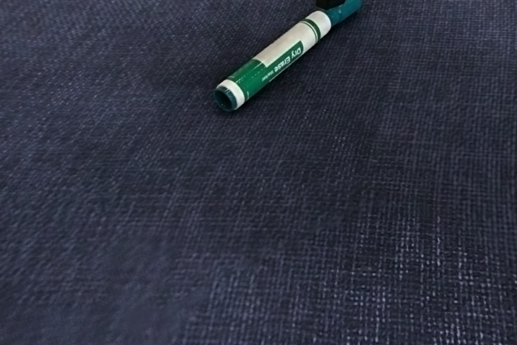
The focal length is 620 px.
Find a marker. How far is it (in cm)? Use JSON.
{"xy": [288, 53], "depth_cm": 37.8}
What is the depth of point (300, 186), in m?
0.318
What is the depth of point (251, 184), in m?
0.321
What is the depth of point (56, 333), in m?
0.267
